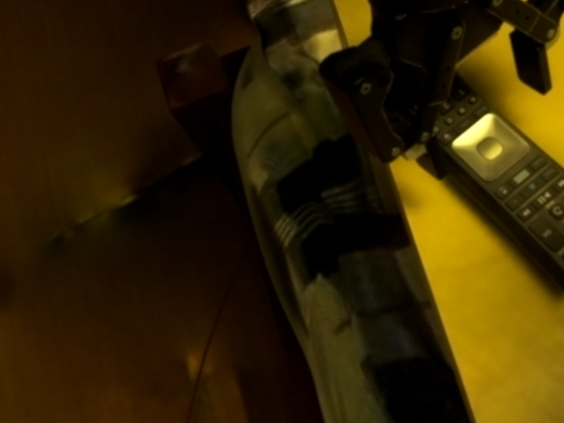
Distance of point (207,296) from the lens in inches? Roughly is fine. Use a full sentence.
Point (207,296) appears at a camera distance of 65 inches.
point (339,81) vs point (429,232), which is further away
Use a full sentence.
Comparing point (429,232) and point (339,81), the more distant object is point (429,232).
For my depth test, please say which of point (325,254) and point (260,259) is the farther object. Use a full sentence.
Given point (325,254) and point (260,259), the farther one from the lens is point (260,259).
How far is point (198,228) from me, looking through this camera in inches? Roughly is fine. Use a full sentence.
Measured from the camera, point (198,228) is 67 inches away.
